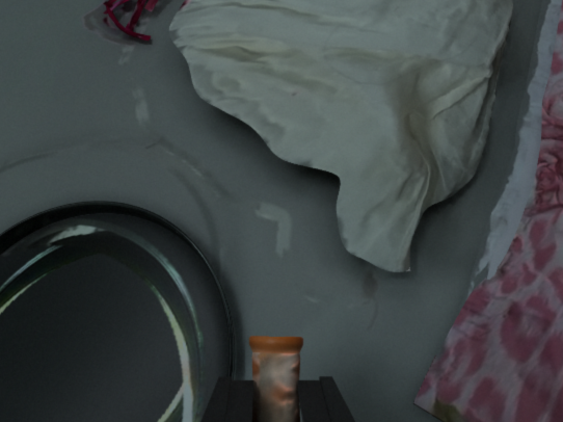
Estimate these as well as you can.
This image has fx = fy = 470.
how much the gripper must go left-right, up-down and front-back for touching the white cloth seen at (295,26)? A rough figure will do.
To bring the fingertips to the white cloth seen at (295,26), the gripper must move 2 cm right, 17 cm up and 15 cm forward.
